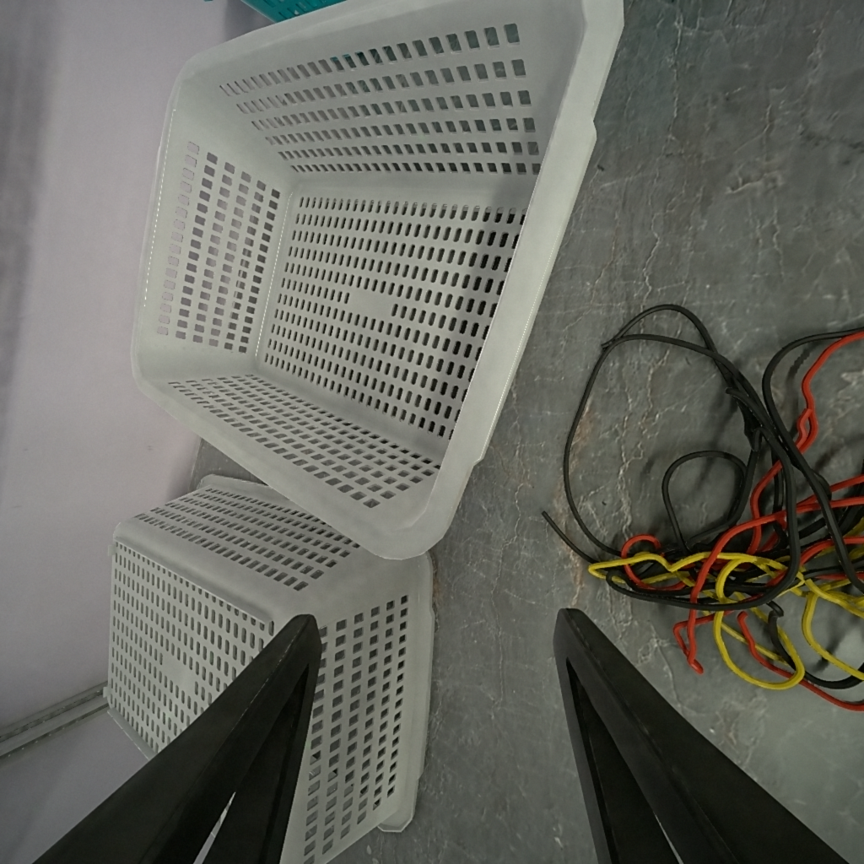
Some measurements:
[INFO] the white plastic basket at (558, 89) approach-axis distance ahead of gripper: 16.1 centimetres
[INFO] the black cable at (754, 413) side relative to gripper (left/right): right
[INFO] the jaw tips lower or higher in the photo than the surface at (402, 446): lower
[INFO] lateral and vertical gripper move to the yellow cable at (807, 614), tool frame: right: 16.9 centimetres / down: 5.7 centimetres
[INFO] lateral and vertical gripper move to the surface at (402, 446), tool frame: left: 2.4 centimetres / down: 4.0 centimetres
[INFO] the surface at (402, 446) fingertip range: 19.3 centimetres
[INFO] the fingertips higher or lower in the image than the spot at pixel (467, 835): higher
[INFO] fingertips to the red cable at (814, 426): 20.3 centimetres
